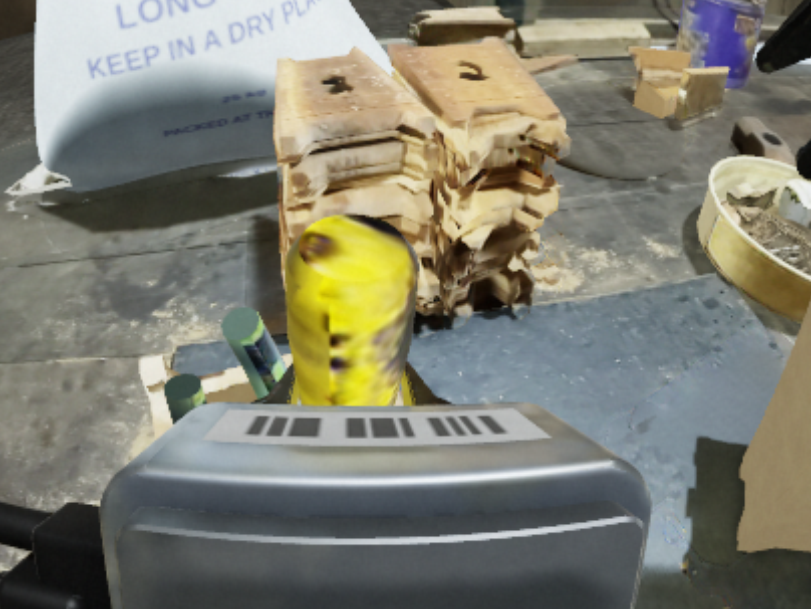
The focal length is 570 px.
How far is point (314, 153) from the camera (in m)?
0.400
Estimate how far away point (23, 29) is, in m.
1.666
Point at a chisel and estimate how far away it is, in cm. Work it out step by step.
Location: (348, 344)
Edges: (287, 309), (415, 309)
Apparent size = 415 - 287 = 128 px
Physical size ≈ 3.4 cm
Depth = focal length · physical size / apparent size = 570 · 3.4 / 128 = 15.1 cm
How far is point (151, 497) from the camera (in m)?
0.035
